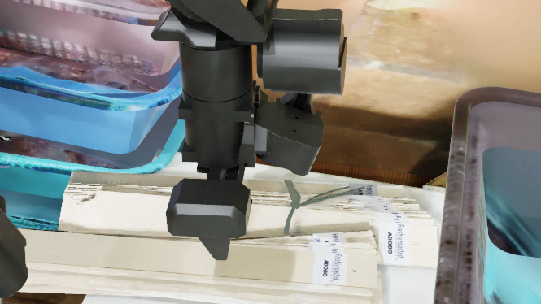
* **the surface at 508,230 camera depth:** 93 centimeters
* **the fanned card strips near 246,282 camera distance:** 97 centimeters
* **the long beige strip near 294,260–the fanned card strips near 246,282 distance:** 5 centimeters
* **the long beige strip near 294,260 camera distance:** 100 centimeters
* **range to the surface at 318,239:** 105 centimeters
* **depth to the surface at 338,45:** 84 centimeters
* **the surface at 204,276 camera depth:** 98 centimeters
